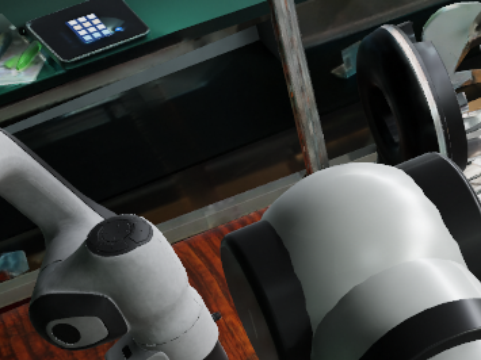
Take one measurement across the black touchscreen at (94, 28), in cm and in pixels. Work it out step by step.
True size ≈ 19.4 cm
Edges: (42, 47), (136, 14)
Size in pixels = √((136 - 42)² + (47 - 14)²) = 100 px
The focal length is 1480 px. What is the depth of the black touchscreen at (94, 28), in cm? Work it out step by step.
Depth = focal length · true size / size in pixels = 1480 · 19.4 / 100 = 287.1 cm
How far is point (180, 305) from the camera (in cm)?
160.3
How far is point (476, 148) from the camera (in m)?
2.183
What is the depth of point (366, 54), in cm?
212.9
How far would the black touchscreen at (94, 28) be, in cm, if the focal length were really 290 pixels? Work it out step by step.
Depth = focal length · true size / size in pixels = 290 · 19.4 / 100 = 56.3 cm
